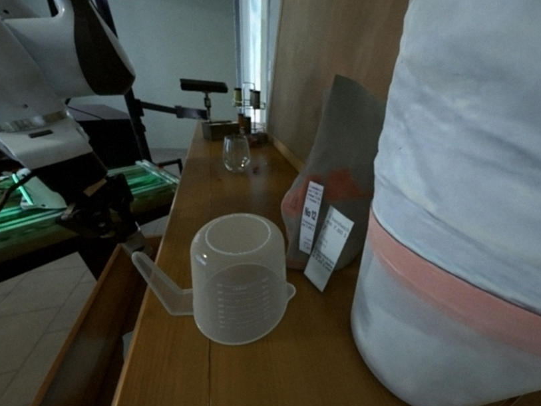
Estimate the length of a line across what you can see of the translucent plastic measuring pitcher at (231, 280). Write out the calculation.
Actual span ≈ 16.8 cm
Opposite edges: (165, 308), (285, 259)
Apparent span = √((285 − 165)² + (308 − 259)²) = 130 px
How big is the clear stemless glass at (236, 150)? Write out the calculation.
Actual span ≈ 12.6 cm
Opposite edges: (236, 135), (236, 172)
Apparent span = 172 − 135 = 37 px
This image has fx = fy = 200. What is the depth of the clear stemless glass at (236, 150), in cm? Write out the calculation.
Distance = focal length × actual span ÷ apparent span = 200 × 12.6 ÷ 37 = 68.1 cm
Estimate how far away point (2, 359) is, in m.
0.861
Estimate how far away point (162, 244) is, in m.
0.367
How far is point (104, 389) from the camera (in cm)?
37.2
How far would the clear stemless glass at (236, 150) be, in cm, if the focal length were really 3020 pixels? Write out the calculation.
Distance = focal length × actual span ÷ apparent span = 3020 × 12.6 ÷ 37 = 1028.4 cm
